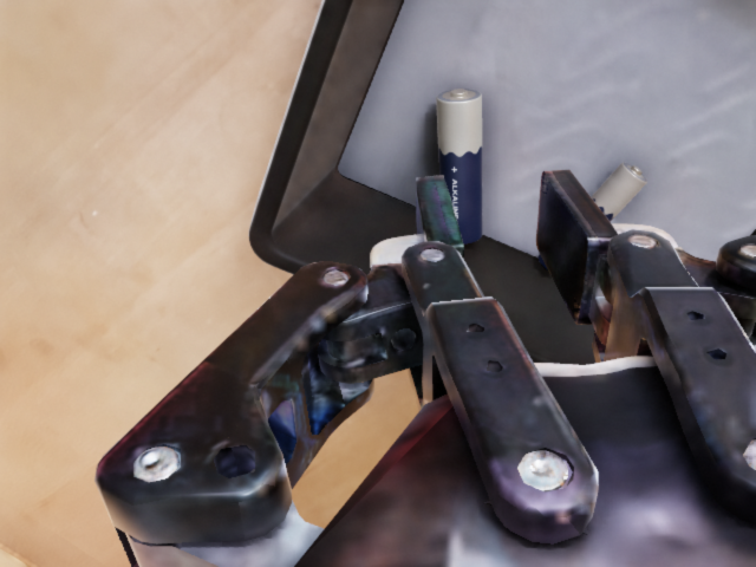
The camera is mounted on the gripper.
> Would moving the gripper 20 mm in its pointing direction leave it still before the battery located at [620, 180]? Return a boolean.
True
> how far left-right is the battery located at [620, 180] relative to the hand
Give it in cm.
That's 5.0 cm right.
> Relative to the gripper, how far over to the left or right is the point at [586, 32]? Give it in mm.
About 35 mm right, I think.
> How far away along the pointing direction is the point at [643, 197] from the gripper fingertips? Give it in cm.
Estimated 5.0 cm.
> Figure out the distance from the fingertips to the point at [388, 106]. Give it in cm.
I'd put it at 6.7 cm.
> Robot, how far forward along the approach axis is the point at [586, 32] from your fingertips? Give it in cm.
Looks like 5.3 cm.
